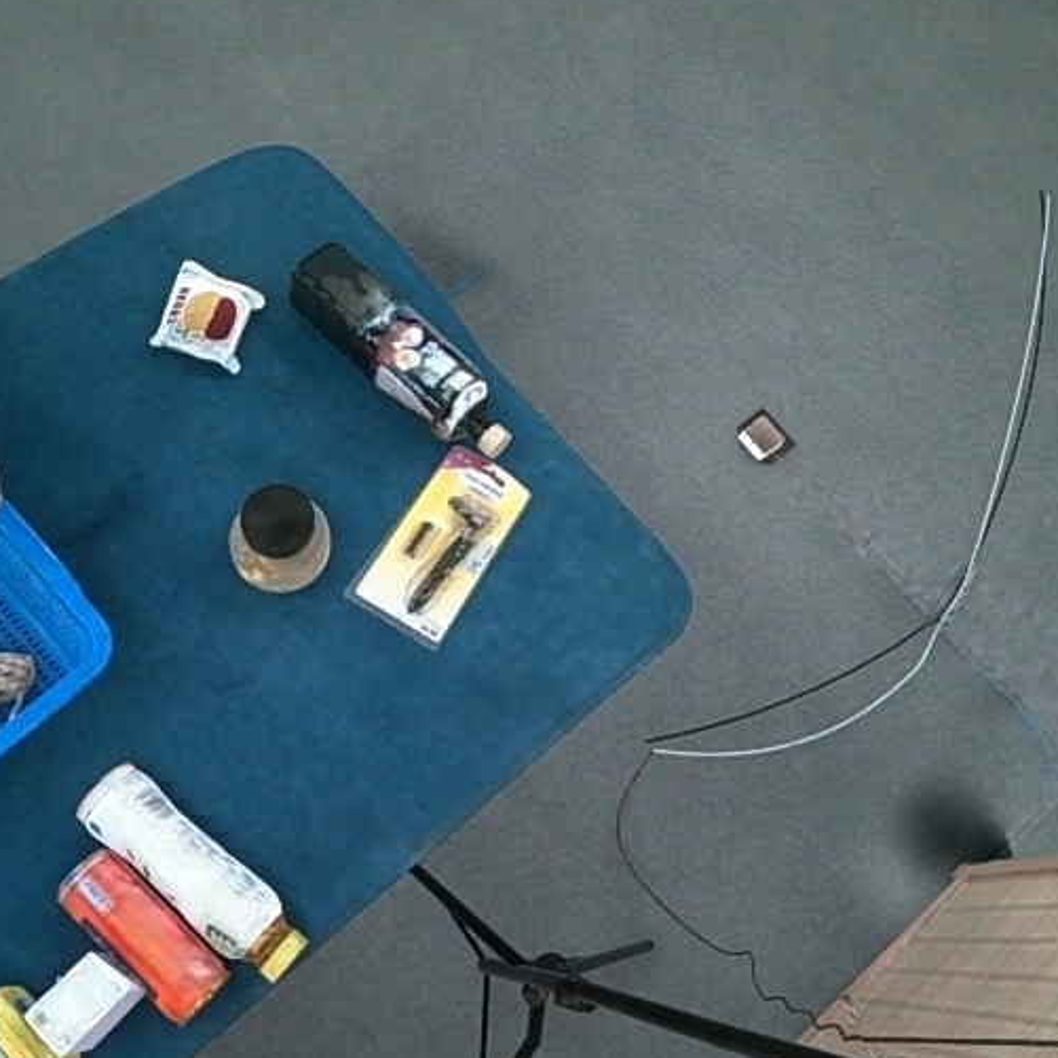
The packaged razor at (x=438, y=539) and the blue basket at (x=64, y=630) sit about 0.352 m from each other.
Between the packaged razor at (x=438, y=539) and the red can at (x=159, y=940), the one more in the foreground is the red can.
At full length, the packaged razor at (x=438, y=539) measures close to 0.199 m.
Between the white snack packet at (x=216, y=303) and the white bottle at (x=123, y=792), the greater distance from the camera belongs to the white snack packet.
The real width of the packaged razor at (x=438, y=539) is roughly 0.098 m.
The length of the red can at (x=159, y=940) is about 0.149 m.
